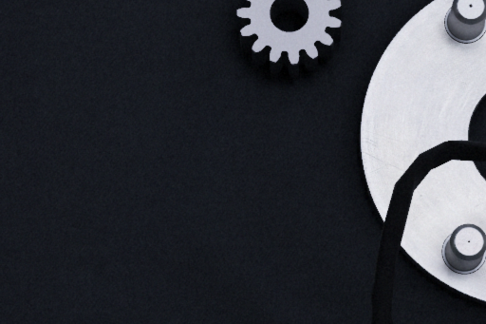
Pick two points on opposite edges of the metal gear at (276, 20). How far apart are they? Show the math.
True size ≈ 4.2 cm
Opposite edges: (236, 20), (340, 20)
Size in pixels = 340 − 236 = 104 px
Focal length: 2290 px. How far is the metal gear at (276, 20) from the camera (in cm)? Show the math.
Depth = focal length × true size / size in pixels = 2290 × 4.2 / 104 = 92.5 cm
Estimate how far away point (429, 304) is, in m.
0.905
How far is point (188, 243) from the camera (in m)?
0.910
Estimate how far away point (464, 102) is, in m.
0.915
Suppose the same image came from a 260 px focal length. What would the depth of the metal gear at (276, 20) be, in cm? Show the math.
Depth = focal length × true size / size in pixels = 260 × 4.2 / 104 = 10.5 cm
